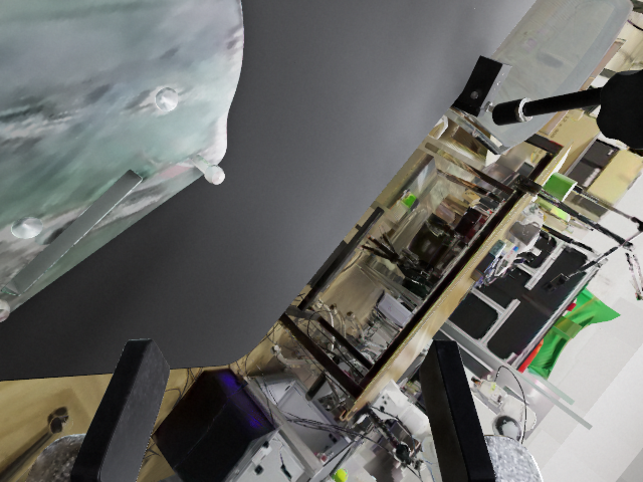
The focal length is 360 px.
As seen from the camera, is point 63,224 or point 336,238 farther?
point 336,238

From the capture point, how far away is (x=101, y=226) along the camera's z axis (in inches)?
8.47

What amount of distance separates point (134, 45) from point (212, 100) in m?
0.05

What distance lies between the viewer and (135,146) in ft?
0.66

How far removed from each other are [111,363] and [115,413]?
10.87 inches

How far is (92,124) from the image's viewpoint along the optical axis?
0.18 meters

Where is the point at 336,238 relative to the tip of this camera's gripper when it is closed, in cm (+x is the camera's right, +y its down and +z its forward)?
(3.0, -3.0, 38.8)

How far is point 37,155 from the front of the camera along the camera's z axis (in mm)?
170

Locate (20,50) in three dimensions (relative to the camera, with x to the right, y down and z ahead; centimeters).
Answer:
(-12.2, -7.7, 14.4)

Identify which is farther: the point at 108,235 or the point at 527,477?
the point at 108,235

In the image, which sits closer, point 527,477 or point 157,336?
point 527,477

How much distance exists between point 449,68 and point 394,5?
0.18 metres

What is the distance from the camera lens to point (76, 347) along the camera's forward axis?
28.3 cm

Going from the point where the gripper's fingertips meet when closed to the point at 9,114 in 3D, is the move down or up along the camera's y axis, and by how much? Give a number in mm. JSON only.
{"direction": "up", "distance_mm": 81}

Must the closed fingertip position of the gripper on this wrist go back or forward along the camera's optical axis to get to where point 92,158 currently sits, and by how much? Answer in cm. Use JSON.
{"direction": "forward", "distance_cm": 6.4}

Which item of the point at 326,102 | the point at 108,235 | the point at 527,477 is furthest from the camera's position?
the point at 326,102

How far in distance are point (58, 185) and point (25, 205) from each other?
0.057 ft

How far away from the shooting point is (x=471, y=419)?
0.302 ft

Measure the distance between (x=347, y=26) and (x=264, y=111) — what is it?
99mm

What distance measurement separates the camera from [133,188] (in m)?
0.21

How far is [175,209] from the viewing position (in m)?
0.27

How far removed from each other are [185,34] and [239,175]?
0.13 m

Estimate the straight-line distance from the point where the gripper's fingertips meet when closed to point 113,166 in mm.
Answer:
147

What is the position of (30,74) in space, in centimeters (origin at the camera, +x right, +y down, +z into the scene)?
(-12.3, -7.0, 15.1)

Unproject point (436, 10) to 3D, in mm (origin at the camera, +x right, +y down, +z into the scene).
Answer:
(118, -237, 367)

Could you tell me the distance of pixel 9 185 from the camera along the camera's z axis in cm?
16.8

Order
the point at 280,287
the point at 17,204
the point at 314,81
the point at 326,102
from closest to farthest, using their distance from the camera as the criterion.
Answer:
the point at 17,204, the point at 314,81, the point at 326,102, the point at 280,287
